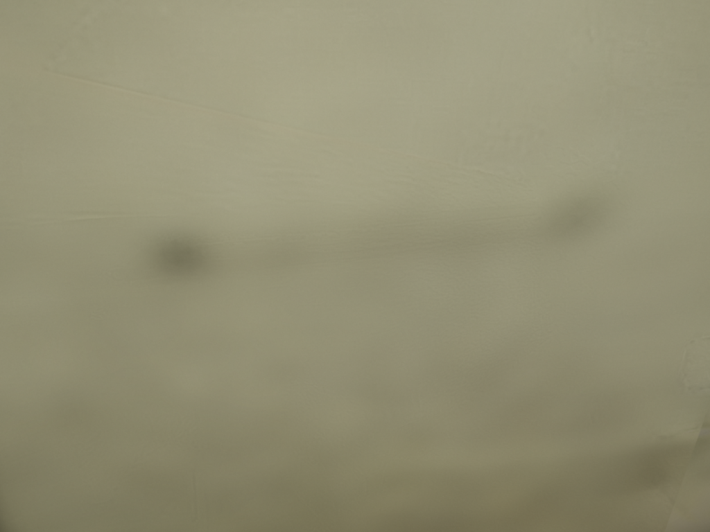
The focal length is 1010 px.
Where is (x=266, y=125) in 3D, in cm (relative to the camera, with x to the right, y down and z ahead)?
(-11.9, -19.0, 136.5)

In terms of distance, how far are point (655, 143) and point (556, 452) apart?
2.383ft

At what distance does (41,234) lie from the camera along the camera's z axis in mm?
1434

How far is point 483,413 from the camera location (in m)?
1.849

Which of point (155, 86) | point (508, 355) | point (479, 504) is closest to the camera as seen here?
point (155, 86)

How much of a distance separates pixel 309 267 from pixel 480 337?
0.346 meters

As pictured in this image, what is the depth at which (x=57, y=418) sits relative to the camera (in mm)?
1695

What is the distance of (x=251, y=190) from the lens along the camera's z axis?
1.436 meters

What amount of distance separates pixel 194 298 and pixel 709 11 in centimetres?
84.4

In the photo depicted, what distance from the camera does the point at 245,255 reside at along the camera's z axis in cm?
151.4

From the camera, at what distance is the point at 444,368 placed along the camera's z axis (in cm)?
175.1

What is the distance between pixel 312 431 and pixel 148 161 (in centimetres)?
65.1

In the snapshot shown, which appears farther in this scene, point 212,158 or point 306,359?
point 306,359

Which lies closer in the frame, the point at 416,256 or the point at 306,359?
the point at 416,256

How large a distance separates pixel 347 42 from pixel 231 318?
50.9 centimetres

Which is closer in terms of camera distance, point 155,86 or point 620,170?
point 155,86

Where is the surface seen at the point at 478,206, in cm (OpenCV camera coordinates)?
(18.5, -8.9, 151.6)

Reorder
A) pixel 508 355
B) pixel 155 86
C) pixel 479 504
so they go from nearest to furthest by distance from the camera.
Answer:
1. pixel 155 86
2. pixel 508 355
3. pixel 479 504

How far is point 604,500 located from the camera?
6.892 ft

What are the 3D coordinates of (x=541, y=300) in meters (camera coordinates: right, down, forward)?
(0.308, 0.057, 1.671)

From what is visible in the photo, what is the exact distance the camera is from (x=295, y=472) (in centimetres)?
188.7

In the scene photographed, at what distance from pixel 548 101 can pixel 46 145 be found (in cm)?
68.3

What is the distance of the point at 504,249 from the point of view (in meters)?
1.583
